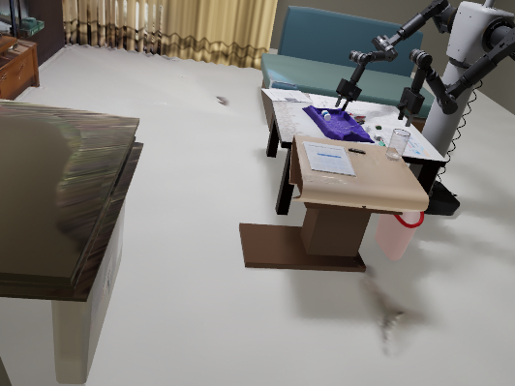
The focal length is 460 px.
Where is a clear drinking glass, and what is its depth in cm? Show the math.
Position in the image: (399, 134)
Opposite edges: (392, 160), (402, 129)
Size in pixels = √((402 - 392)² + (160 - 129)²) = 33 px
Physical size ≈ 15.1 cm
Depth = focal length × physical size / size in pixels = 460 × 15.1 / 33 = 210.5 cm
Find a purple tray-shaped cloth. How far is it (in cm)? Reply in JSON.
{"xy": [337, 123], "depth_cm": 253.4}
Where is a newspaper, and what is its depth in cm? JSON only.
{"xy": [328, 156], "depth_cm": 200.6}
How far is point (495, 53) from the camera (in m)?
2.096
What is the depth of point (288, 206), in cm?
243.7
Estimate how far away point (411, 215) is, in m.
2.374
